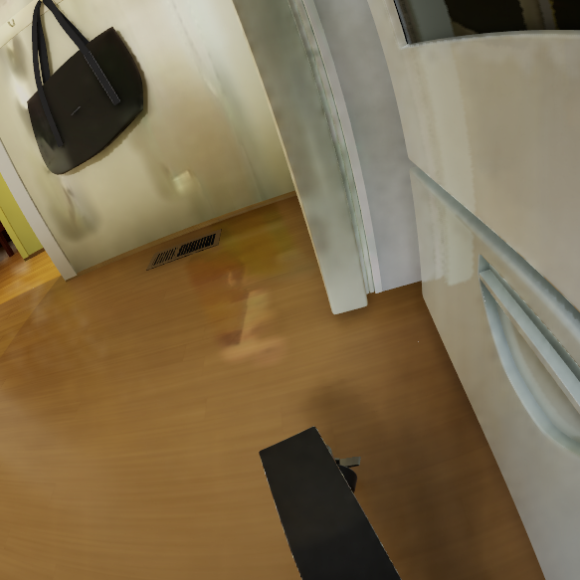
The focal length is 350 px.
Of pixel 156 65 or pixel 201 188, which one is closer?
pixel 156 65

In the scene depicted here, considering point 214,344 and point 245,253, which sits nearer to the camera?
point 214,344

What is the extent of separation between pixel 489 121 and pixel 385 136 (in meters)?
0.320

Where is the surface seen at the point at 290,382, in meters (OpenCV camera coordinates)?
(0.003, 0.160, 0.590)

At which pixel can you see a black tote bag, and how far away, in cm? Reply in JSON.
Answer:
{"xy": [80, 131], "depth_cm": 102.7}

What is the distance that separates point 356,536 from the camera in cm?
22.8

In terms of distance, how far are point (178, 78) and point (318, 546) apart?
1.313 meters

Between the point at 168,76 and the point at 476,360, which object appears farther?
the point at 168,76

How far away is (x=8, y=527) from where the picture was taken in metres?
0.420

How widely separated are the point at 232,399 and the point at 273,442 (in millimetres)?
128

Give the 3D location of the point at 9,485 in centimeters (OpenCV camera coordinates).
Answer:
(-61.6, 44.6, 51.2)

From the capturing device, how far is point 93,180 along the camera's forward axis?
1.200 meters

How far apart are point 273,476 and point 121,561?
32.3 cm

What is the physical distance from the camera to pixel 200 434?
547 millimetres

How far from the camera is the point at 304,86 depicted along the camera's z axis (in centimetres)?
43.2

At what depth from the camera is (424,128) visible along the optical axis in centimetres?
31.4

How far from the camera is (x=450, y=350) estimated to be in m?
0.422

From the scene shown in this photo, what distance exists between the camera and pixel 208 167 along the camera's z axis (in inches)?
48.58
